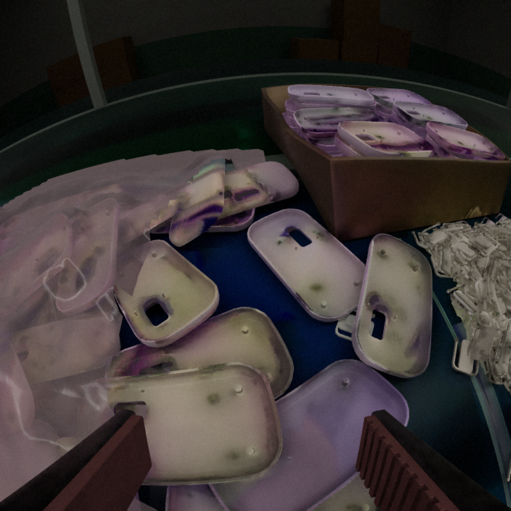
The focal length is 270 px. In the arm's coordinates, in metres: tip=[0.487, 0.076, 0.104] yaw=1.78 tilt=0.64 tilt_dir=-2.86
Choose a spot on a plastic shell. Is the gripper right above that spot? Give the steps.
Plastic shell: at (219, 436)
Spot straight below the gripper: (257, 442)
Error right in the picture ≈ -0.015 m
Error up in the picture ≈ 0.002 m
Picture right, in the arm's axes = (cos(yaw), sin(yaw)) = (cos(1.78), sin(1.78)) = (-0.208, 0.978)
Picture up, in the arm's axes = (-sin(yaw), cos(yaw)) = (-0.978, -0.208)
Move = error right · picture right + error up · picture up = -0.015 · (-0.208, 0.978) + 0.002 · (-0.978, -0.208) = (0.001, -0.015) m
Target = tip + move = (0.487, 0.076) + (0.001, -0.015) = (0.488, 0.061) m
Distance to move = √(0.001² + (-0.015)²) = 0.015 m
Lined up (within 0.02 m)? 0.015 < 0.02, so yes
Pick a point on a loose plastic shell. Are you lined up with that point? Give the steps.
Loose plastic shell: at (330, 271)
Spot straight below the gripper: (257, 442)
Error right in the picture ≈ 0.044 m
Error up in the picture ≈ 0.094 m
Picture right, in the arm's axes = (cos(yaw), sin(yaw)) = (cos(1.78), sin(1.78)) = (-0.208, 0.978)
Picture up, in the arm's axes = (-sin(yaw), cos(yaw)) = (-0.978, -0.208)
Move = error right · picture right + error up · picture up = 0.044 · (-0.208, 0.978) + 0.094 · (-0.978, -0.208) = (-0.101, 0.023) m
Target = tip + move = (0.487, 0.076) + (-0.101, 0.023) = (0.386, 0.099) m
Distance to move = √((-0.101)² + 0.023²) = 0.104 m
Lined up (within 0.02 m)? 0.104 ≥ 0.02, so no
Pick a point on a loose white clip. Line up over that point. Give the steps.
Loose white clip: at (464, 366)
Spot straight below the gripper: (257, 442)
Error right in the picture ≈ 0.113 m
Error up in the picture ≈ 0.021 m
Picture right, in the arm's axes = (cos(yaw), sin(yaw)) = (cos(1.78), sin(1.78)) = (-0.208, 0.978)
Picture up, in the arm's axes = (-sin(yaw), cos(yaw)) = (-0.978, -0.208)
Move = error right · picture right + error up · picture up = 0.113 · (-0.208, 0.978) + 0.021 · (-0.978, -0.208) = (-0.044, 0.106) m
Target = tip + move = (0.487, 0.076) + (-0.044, 0.106) = (0.443, 0.182) m
Distance to move = √((-0.044)² + 0.106²) = 0.115 m
Already lined up (within 0.02 m)? 0.115 ≥ 0.02, so no
